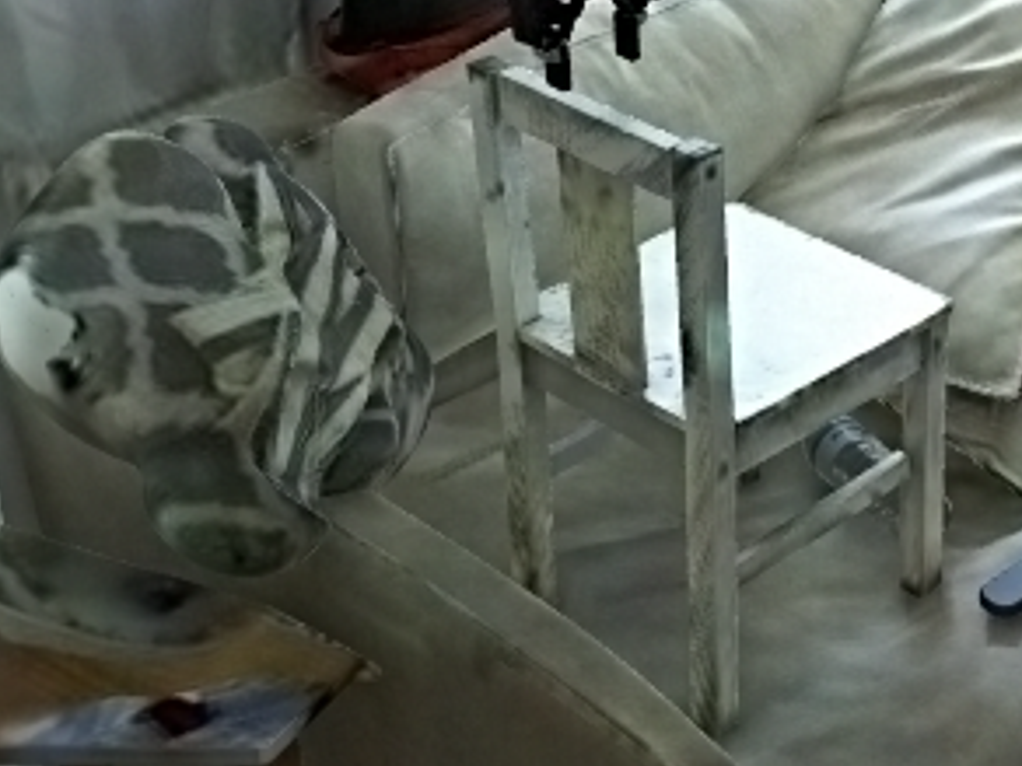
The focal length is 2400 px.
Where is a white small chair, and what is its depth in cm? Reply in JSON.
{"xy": [764, 344], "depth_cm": 197.8}
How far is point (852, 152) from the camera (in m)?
2.415
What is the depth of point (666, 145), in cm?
178.0
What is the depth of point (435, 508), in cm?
227.1
